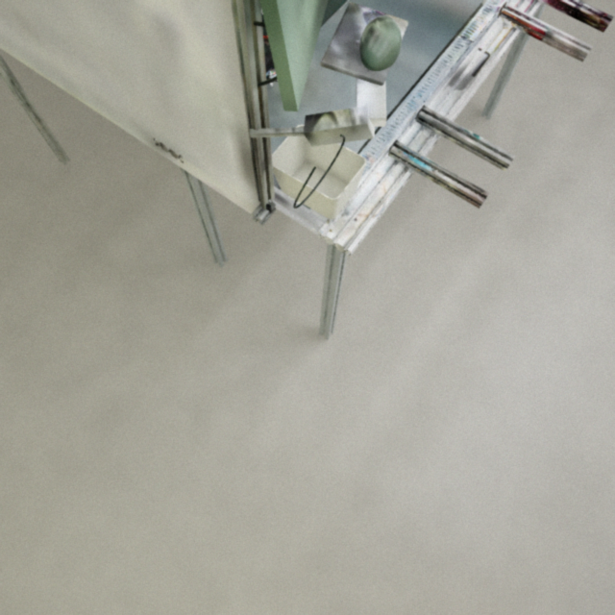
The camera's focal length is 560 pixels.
point [61, 11] distance from viewpoint = 110.4 cm
viewer distance to point [153, 40] = 97.7 cm
less depth (point [435, 104] vs point [102, 61]) = Point [102, 61]
estimated depth of point [405, 183] = 132.3 cm
